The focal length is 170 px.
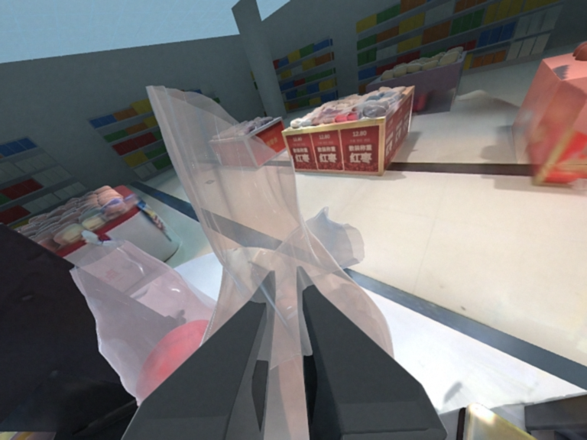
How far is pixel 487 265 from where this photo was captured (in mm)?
1135

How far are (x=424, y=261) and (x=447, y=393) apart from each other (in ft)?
3.94

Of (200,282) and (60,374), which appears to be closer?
(60,374)

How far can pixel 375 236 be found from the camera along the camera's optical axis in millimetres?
1557

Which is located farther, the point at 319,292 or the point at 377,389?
the point at 319,292

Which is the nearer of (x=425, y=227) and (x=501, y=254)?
(x=501, y=254)

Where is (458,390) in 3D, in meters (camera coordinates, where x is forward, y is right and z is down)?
(0.287, 0.272, 0.281)

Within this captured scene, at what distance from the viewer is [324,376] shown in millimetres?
40

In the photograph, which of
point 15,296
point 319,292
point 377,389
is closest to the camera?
point 377,389

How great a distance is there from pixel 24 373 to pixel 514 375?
706 millimetres

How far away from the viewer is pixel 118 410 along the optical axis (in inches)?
13.68

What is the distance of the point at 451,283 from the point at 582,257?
723mm

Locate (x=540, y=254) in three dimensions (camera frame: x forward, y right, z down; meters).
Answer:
(1.096, 1.551, 0.218)

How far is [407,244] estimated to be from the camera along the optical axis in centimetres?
140.6

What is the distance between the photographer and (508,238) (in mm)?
1223

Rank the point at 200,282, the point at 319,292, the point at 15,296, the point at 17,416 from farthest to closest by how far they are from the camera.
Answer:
1. the point at 200,282
2. the point at 17,416
3. the point at 15,296
4. the point at 319,292

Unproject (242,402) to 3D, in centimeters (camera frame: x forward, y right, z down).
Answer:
(4.1, -1.2, 4.3)

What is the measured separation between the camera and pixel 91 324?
31.0cm

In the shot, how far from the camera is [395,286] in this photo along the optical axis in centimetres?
119.7

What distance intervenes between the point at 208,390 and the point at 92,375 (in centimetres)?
44.8

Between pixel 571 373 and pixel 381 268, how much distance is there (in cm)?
82.6

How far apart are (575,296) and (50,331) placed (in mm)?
1956

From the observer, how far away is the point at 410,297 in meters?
1.12
